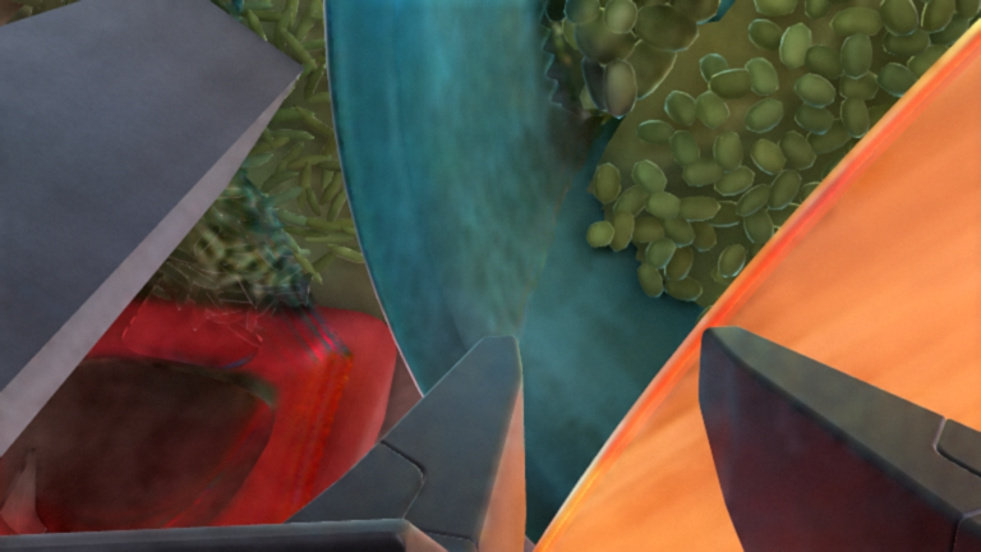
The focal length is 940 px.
1. Give the depth of the spot at (585, 17) relative to the camera. Give it in centimetres.
27.2 centimetres.
2. Estimate the straight-line distance from the gripper tips to the spot at (855, 125). Give it in centimetres.
22.5 centimetres.
3. What's the distance to the spot at (648, 128) from the camera position? Give it in centimetres.
32.3 centimetres.
4. Which vertical way does the arm shift, in its camera's picture, to aim straight at the spot at (585, 17)?
Up.
5. left or right to line up w/ the spot at (648, 128)?
Right.
